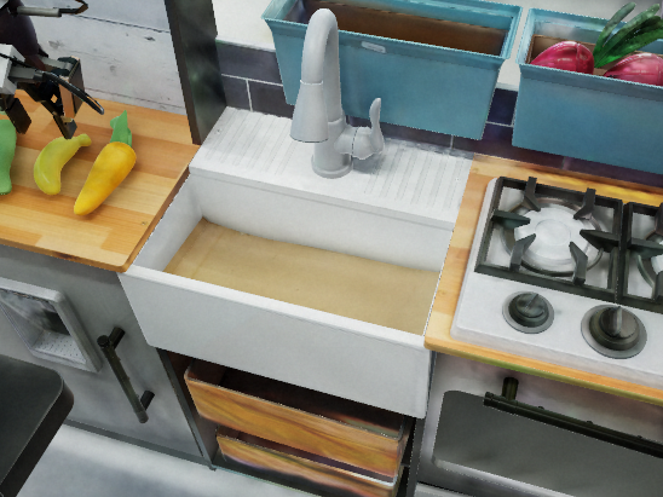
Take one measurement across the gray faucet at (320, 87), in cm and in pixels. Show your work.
Real span ~ 12.3 cm
Endpoints: (312, 142), (333, 13)
Apparent span = sqrt((333 - 312)**2 + (142 - 13)**2) = 131 px
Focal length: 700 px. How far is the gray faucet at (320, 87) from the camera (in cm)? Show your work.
Distance from the camera = focal length * real span / apparent span = 700 * 12.3 / 131 = 65.7 cm
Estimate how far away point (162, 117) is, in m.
0.884
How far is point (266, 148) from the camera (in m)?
0.848
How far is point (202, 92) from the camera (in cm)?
82.1
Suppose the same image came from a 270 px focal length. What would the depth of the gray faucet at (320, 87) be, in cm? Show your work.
Distance from the camera = focal length * real span / apparent span = 270 * 12.3 / 131 = 25.4 cm
